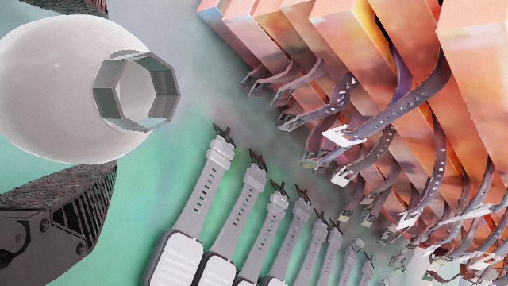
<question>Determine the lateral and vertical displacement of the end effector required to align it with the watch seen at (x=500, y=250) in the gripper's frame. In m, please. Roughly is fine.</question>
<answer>0.21 m to the right / 0.09 m down</answer>
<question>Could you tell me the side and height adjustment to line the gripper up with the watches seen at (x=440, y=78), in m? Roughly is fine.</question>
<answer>0.16 m to the right / 0.01 m up</answer>
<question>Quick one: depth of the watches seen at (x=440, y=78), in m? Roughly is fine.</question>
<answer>0.20 m</answer>
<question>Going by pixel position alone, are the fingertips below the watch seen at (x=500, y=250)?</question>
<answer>no</answer>
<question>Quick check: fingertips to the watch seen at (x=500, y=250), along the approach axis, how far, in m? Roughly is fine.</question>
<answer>0.04 m</answer>
